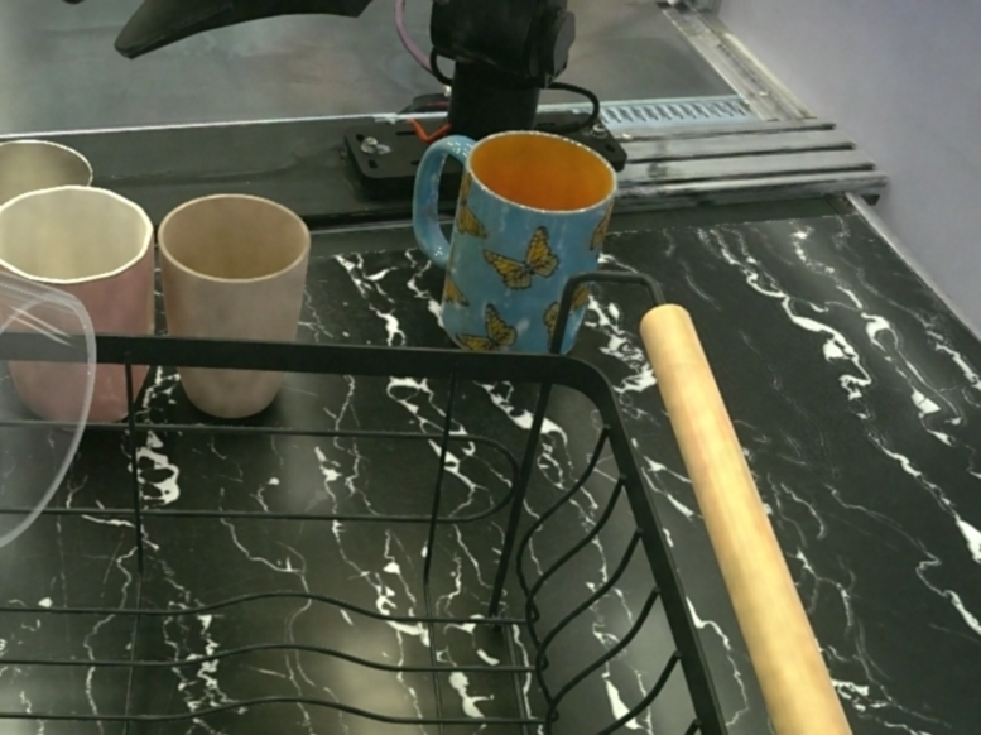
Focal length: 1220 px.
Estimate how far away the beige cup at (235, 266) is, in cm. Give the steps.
Real size ≈ 7.4 cm
Edge pixels: (160, 262), (306, 270)
Apparent size = √((306 − 160)² + (270 − 262)²) = 146 px
Distance = focal length × real size / apparent size = 1220 × 7.4 / 146 = 61.8 cm
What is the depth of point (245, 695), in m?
0.550
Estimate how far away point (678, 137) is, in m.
0.964
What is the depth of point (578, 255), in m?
0.675
